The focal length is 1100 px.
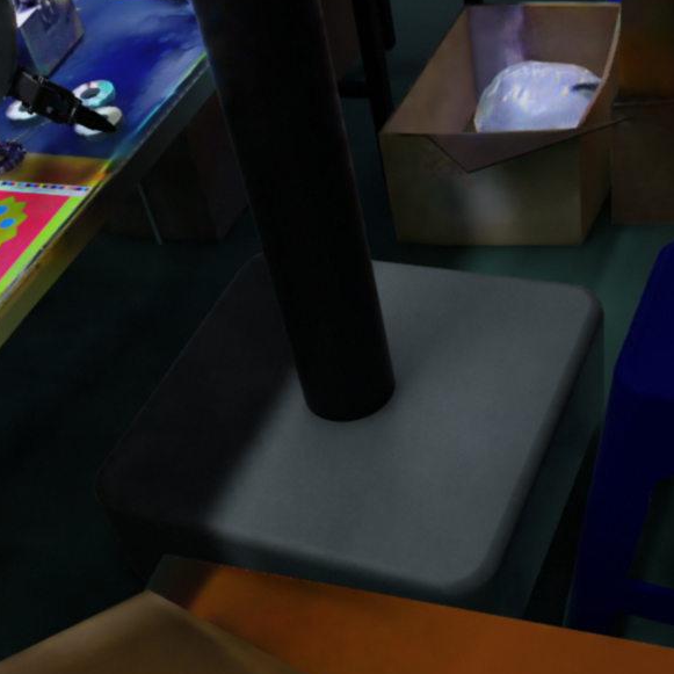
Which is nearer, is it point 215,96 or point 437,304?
point 437,304

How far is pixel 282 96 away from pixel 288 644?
57.3 cm

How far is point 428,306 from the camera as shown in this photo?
5.411 ft

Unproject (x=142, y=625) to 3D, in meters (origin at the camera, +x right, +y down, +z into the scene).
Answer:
(-0.167, 0.248, 0.919)

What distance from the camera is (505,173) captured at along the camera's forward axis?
201.6 cm

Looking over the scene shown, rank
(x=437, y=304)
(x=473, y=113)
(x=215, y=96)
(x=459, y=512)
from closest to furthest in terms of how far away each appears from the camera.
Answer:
(x=459, y=512)
(x=437, y=304)
(x=215, y=96)
(x=473, y=113)

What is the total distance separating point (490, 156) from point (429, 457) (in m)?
0.670

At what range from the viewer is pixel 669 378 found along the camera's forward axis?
3.893 ft

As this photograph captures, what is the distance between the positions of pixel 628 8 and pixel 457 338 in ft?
2.130

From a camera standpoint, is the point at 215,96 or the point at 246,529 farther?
the point at 215,96

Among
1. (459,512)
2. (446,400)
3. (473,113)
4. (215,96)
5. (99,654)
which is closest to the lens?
(99,654)

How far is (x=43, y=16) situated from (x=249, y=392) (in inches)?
22.64

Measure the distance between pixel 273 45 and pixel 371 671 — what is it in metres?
0.637

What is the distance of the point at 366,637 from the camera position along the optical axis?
110.5 cm

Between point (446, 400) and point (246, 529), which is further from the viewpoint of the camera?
point (446, 400)

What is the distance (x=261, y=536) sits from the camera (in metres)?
1.382

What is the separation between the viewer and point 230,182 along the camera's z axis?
2.318m

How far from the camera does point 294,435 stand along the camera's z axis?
4.928 feet

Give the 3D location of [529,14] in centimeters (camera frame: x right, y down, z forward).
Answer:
(38.0, -64.0, 229.9)

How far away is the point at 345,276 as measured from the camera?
1349 mm

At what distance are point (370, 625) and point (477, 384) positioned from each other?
1.591 ft

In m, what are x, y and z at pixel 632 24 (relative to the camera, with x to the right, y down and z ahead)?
(0.471, -0.497, 1.862)

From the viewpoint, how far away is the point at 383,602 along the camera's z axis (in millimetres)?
1134
